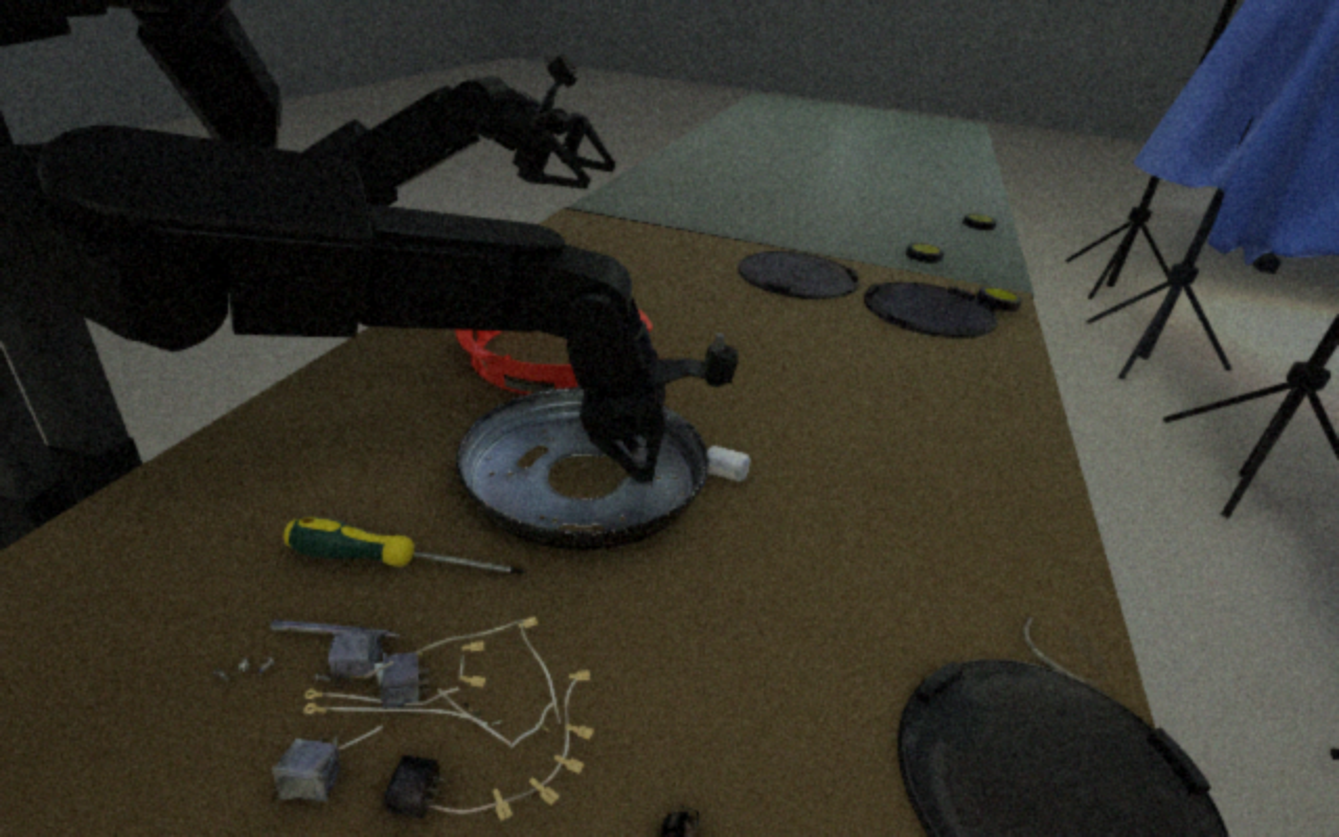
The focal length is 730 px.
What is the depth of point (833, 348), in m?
1.022
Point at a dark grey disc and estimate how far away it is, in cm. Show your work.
Location: (898, 304)
Endpoints: (864, 301), (995, 318)
Size in the image = √((995 - 864)² + (318 - 301)²) = 132 px
True size ≈ 20.6 cm
Distance from the camera = focal length · true size / size in the image = 730 · 20.6 / 132 = 113.9 cm
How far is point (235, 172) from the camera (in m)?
0.448
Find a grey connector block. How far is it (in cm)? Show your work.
Location: (390, 679)
Endpoints: (399, 652), (405, 702)
Size in the image = √((405 - 399)² + (702 - 652)²) = 50 px
True size ≈ 3.3 cm
Distance from the camera = focal length · true size / size in the image = 730 · 3.3 / 50 = 48.2 cm
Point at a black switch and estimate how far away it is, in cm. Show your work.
Location: (411, 781)
Endpoints: (389, 782), (439, 791)
Size in the image = √((439 - 389)² + (791 - 782)²) = 51 px
True size ≈ 3.0 cm
Distance from the camera = focal length · true size / size in the image = 730 · 3.0 / 51 = 42.9 cm
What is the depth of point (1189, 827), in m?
0.469
